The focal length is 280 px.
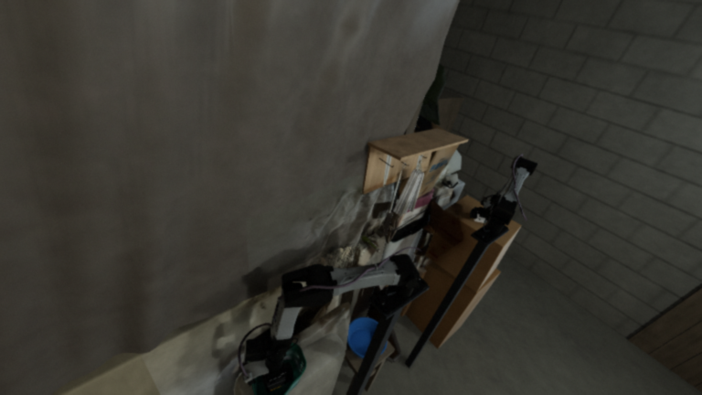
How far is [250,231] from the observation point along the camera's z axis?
0.74 metres

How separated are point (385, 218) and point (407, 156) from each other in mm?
442

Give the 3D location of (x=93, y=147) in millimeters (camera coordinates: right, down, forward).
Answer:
(-392, -76, 426)

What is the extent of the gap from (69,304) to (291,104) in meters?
0.60

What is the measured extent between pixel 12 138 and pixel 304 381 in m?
1.08

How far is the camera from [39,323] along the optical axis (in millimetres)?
535

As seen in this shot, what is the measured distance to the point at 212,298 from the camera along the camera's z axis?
2.574ft

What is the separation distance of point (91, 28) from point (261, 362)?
3.130 feet

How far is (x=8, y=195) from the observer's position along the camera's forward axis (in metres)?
0.41

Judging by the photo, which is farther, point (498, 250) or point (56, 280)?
point (498, 250)

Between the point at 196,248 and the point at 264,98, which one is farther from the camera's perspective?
the point at 196,248

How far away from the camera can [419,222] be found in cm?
186.3

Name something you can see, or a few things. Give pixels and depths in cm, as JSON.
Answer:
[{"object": "wooden hanging rack", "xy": [430, 139], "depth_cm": 102.7}]

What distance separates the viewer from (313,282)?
2.406ft

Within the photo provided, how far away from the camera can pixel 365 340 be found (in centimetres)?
153.2

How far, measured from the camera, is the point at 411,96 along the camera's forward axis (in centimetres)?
90.0

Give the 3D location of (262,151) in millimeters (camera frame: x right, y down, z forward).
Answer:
(-199, -104, 631)

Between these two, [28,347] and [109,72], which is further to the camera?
[28,347]
